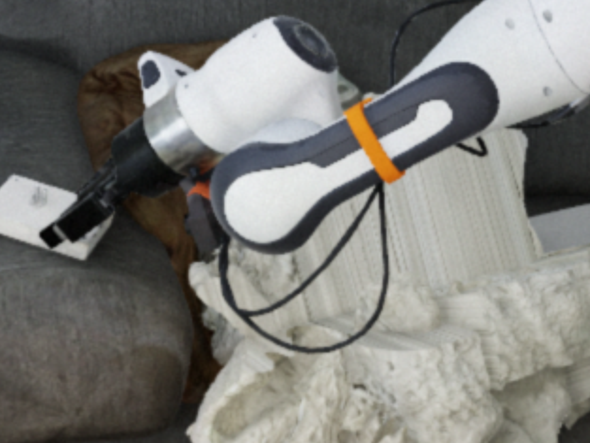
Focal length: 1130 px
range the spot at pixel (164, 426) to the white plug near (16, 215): 29 centimeters
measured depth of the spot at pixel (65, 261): 115 centimeters
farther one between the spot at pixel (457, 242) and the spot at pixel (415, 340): The spot at pixel (457, 242)
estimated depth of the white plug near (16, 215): 114 centimeters
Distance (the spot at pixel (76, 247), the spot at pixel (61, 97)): 34 centimeters
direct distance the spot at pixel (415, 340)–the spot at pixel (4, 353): 42 centimeters
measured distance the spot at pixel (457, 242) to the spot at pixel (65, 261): 52 centimeters
